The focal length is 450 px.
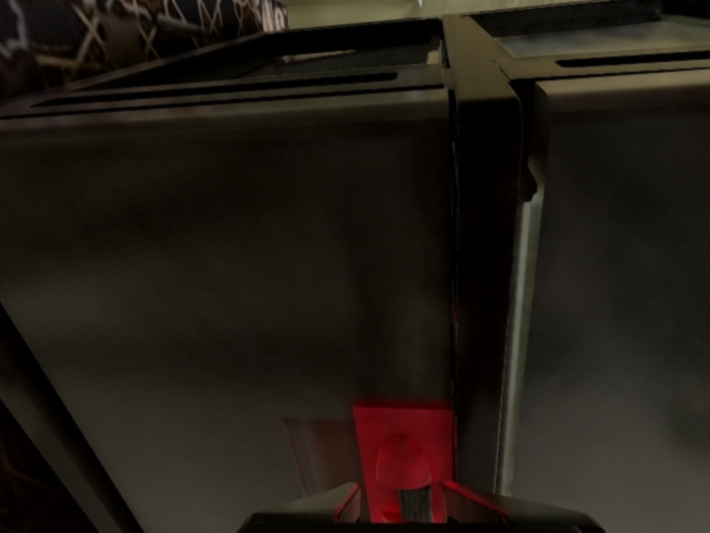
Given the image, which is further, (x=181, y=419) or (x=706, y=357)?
(x=181, y=419)

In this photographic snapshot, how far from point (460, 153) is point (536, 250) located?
35 millimetres

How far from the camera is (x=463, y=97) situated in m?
0.11

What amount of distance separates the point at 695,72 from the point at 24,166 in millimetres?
176

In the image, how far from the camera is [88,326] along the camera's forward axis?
6.26 inches

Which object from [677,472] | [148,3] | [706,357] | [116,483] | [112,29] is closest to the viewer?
[706,357]

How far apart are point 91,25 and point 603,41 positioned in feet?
0.98

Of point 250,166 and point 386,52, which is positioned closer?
point 250,166

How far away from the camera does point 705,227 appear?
10.6 centimetres

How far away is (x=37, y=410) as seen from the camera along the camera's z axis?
181mm

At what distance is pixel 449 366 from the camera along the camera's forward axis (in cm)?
14.4

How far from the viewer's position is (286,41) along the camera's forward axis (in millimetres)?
388

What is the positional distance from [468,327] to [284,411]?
7.8cm

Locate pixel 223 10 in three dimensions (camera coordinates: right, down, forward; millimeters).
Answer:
(-105, -205, 364)

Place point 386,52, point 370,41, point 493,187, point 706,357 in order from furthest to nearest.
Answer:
point 370,41, point 386,52, point 706,357, point 493,187

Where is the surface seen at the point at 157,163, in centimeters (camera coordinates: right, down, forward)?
(-5.2, -2.7, 12.2)

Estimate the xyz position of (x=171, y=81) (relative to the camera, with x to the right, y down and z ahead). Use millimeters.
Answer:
(-101, -103, 253)

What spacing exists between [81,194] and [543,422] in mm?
159

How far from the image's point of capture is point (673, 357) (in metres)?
0.13

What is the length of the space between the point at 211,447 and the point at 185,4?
0.29 metres

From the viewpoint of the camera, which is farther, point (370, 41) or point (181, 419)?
point (370, 41)

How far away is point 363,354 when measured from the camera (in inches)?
5.77

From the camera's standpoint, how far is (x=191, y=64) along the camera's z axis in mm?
274
